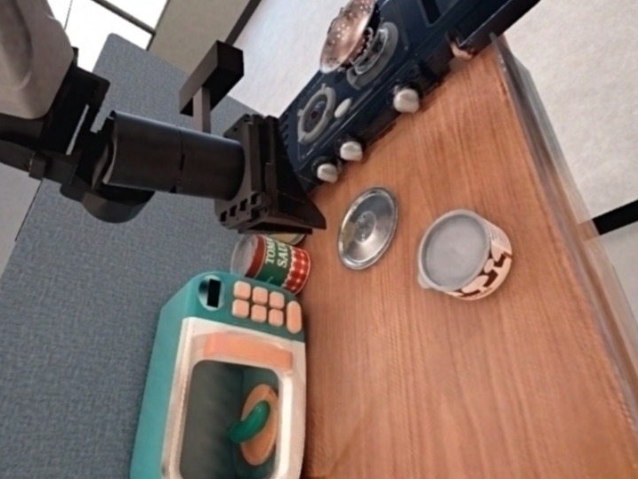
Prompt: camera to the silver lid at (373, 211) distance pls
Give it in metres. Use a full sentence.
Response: Seen from the camera, the silver lid at (373, 211) lies at a depth of 0.450 m.

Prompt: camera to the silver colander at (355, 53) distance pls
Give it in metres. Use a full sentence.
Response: Seen from the camera, the silver colander at (355, 53) lies at a depth of 0.425 m.

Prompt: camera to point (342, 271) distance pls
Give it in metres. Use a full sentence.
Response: Seen from the camera, point (342, 271) lies at a depth of 0.468 m.

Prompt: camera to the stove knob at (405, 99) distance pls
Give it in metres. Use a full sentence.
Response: Seen from the camera, the stove knob at (405, 99) lies at a depth of 0.434 m.

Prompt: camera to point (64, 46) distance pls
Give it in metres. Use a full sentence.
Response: Seen from the camera, point (64, 46) lies at a depth of 0.259 m.

